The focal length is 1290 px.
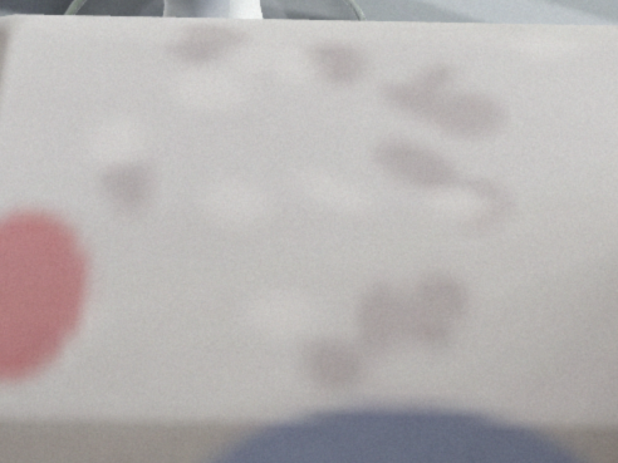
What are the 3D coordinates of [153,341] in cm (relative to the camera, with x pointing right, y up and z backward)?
(-0.9, -0.7, -7.6)

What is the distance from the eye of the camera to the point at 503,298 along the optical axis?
0.256 feet

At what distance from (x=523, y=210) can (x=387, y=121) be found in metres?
0.01

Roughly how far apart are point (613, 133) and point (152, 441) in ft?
0.12

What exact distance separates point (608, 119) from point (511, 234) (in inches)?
0.47

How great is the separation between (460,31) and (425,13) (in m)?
0.11

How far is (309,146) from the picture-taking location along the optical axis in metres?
0.09

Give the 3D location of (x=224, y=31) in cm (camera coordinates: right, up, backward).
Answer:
(-0.6, 1.4, -9.1)

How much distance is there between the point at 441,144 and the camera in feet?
0.28

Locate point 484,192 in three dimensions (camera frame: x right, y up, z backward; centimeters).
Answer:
(1.1, 0.2, -8.3)

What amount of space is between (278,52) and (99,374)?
27 mm

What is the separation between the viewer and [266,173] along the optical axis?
8.3cm

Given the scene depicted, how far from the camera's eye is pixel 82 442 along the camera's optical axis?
7.2cm

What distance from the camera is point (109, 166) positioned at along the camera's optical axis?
0.08 m

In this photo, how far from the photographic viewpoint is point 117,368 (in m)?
0.07

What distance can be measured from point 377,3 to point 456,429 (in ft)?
0.43

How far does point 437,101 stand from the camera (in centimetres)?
8.7

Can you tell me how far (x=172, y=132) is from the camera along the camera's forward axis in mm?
85
